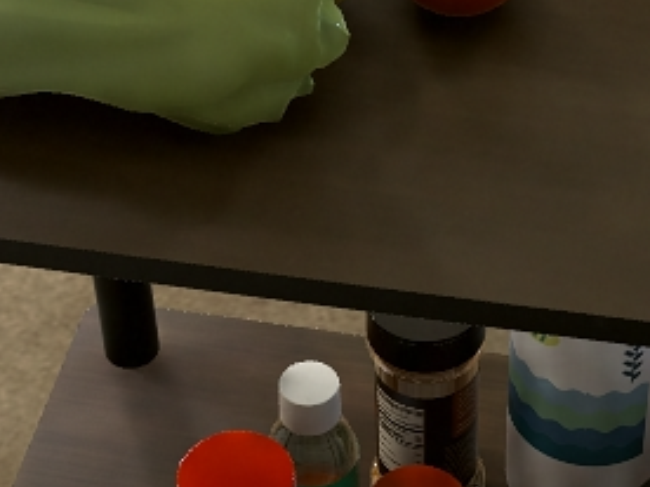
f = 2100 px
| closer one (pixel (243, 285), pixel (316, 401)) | Pixel (243, 285). |
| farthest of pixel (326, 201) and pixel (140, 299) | Pixel (140, 299). |
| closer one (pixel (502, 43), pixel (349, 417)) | Pixel (502, 43). |
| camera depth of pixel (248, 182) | 702 millimeters. |
